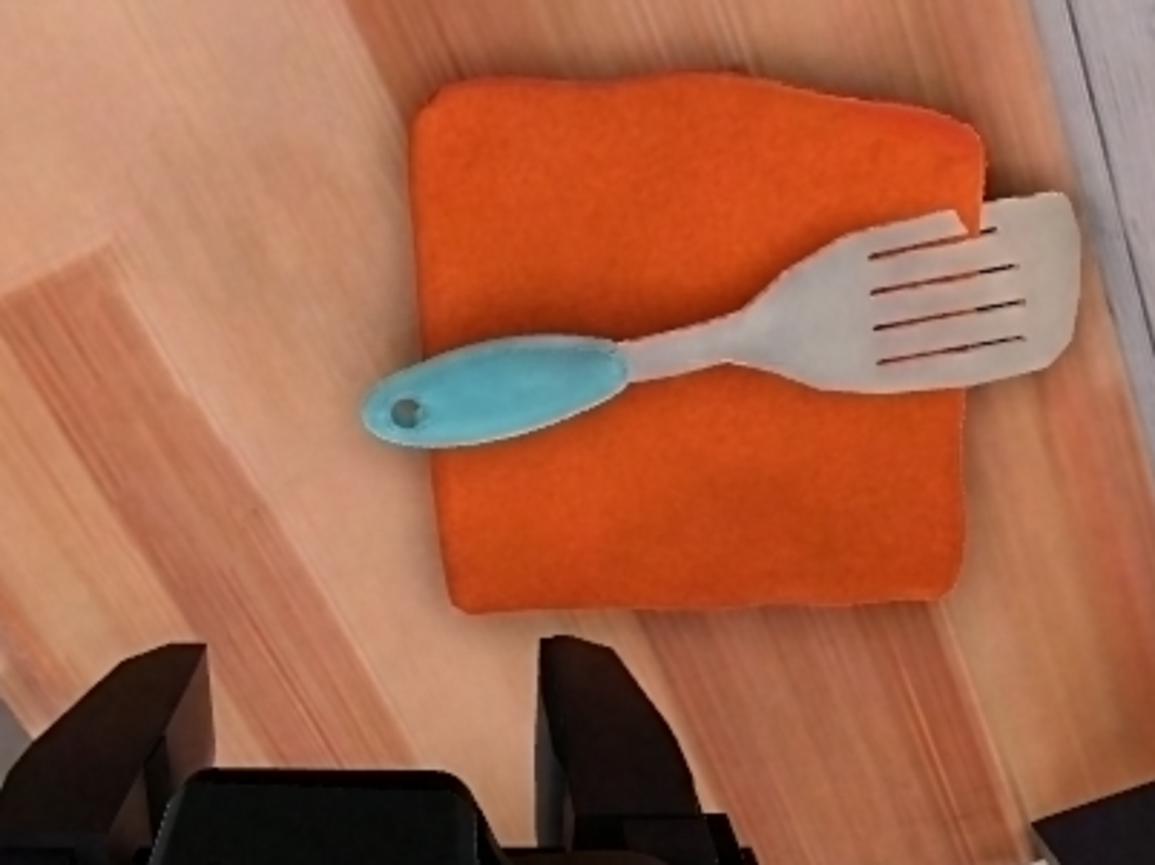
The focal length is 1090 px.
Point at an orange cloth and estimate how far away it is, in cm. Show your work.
Position in the image: (624, 159)
Endpoints: (411, 223), (985, 166)
Span in the image = sqrt((985 - 411)^2 + (223 - 166)^2) = 577 px
Actual span: about 10.5 cm
Depth = focal length * actual span / span in the image = 1090 * 10.5 / 577 = 19.8 cm
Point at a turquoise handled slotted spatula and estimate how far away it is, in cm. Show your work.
Position in the image: (461, 400)
Endpoints: (365, 420), (1080, 272)
Span in the image = sqrt((1080 - 365)^2 + (420 - 272)^2) = 730 px
Actual span: about 13.9 cm
Depth = focal length * actual span / span in the image = 1090 * 13.9 / 730 = 20.8 cm
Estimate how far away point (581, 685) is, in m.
0.153
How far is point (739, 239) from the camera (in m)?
0.206
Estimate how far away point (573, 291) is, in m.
0.210
